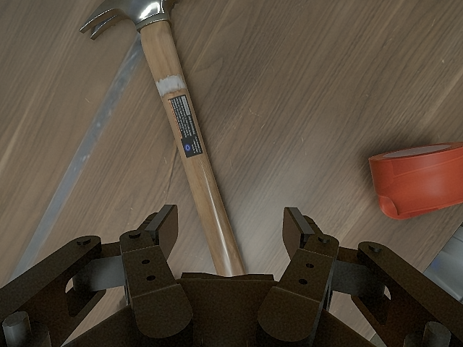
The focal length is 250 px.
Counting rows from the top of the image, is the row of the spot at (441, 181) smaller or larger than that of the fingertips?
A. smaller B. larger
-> A.
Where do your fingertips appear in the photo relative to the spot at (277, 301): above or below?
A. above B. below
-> A.
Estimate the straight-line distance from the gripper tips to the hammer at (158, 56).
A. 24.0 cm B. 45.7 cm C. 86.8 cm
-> A.
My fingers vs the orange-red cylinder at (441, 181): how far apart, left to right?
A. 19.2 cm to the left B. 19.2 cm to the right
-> B.
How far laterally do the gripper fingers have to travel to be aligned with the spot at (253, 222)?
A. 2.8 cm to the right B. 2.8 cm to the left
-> A.
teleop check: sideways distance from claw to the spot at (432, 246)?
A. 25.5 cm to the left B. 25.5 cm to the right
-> B.
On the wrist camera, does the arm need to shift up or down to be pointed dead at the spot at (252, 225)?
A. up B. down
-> B.
